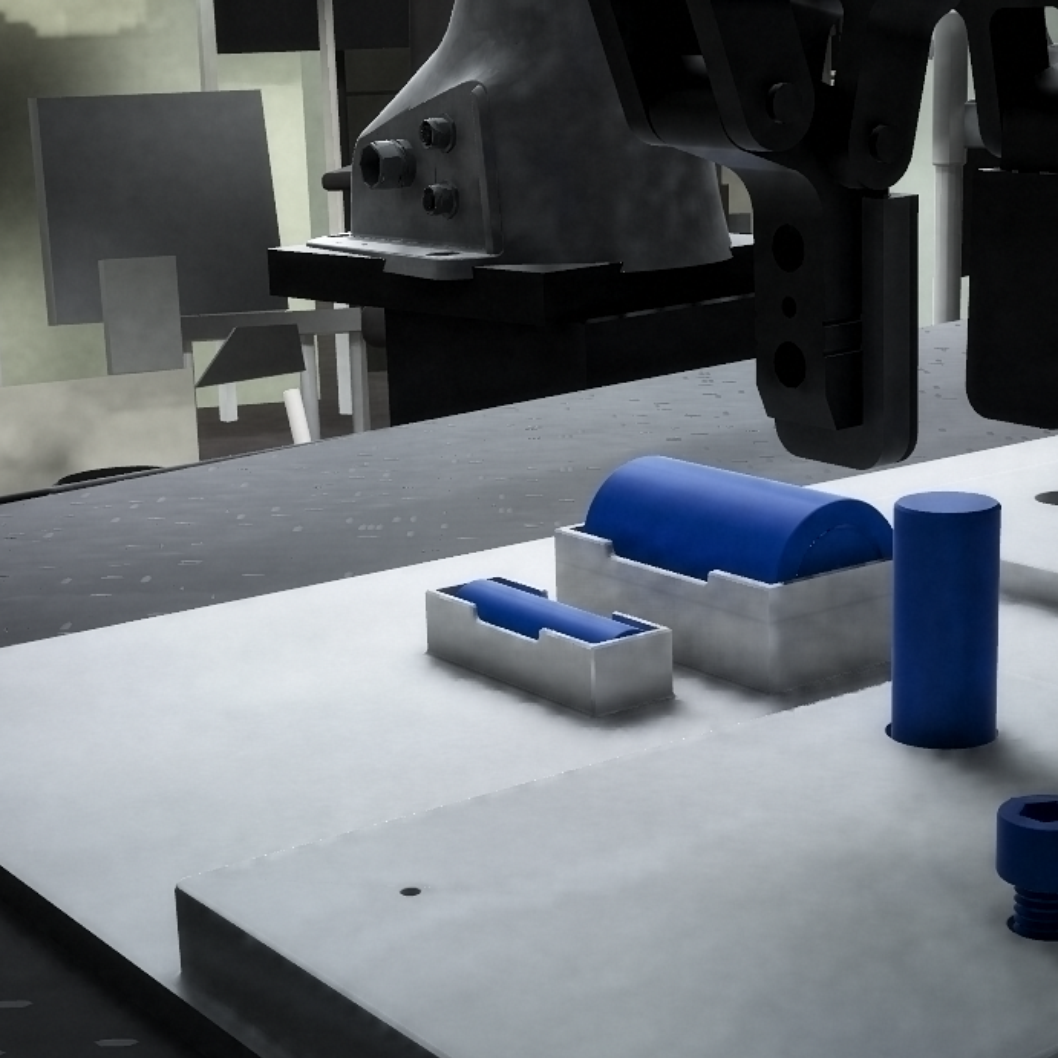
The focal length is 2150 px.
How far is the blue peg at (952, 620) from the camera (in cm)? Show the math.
Actual span ≈ 1.5 cm
Edges: (892, 620), (997, 621)
Span in pixels = √((997 − 892)² + (621 − 620)²) = 105 px
Depth = focal length × actual span / span in pixels = 2150 × 1.5 / 105 = 30.7 cm
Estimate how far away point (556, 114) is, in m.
0.961
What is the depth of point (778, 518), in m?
0.397
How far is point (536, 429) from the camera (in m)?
0.689
